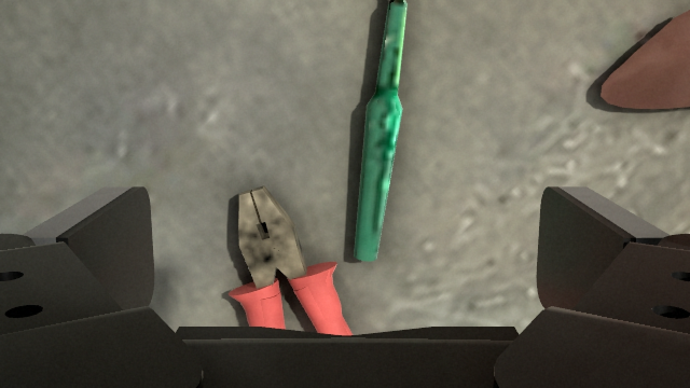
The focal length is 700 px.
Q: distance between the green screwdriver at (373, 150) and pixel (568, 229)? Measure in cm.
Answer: Just about 19.3cm.
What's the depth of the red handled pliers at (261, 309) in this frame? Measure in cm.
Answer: Around 32.2cm.
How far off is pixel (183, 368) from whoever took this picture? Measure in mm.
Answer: Around 35mm.
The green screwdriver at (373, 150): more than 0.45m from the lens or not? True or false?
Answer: False.
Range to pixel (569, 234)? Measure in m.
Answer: The camera is 0.111m from pixel (569, 234).
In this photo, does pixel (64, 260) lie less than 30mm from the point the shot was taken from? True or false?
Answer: False.
